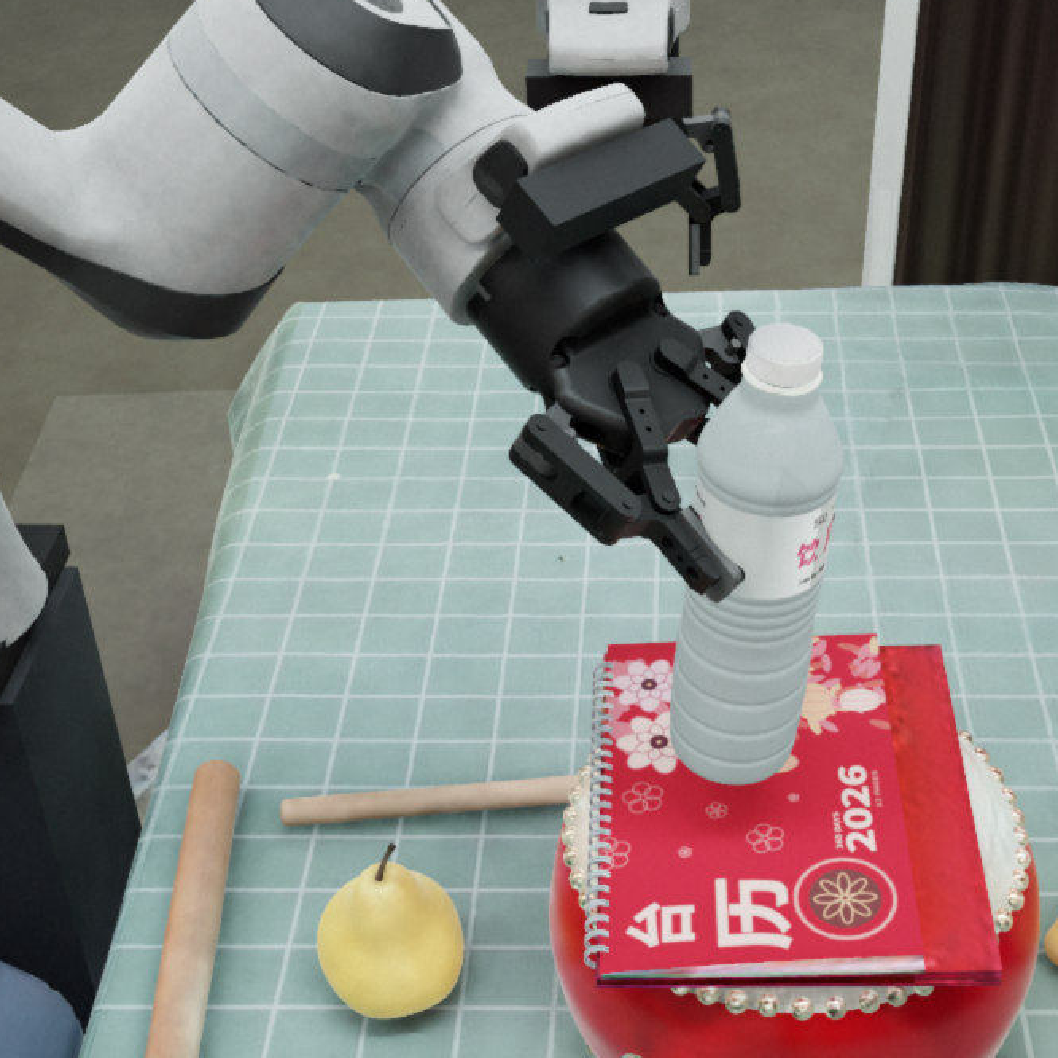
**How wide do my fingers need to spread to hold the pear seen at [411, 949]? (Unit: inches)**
3.0 inches

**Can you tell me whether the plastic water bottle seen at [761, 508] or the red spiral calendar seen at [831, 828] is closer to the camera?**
the plastic water bottle

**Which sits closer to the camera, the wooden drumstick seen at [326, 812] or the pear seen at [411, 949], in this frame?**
the pear

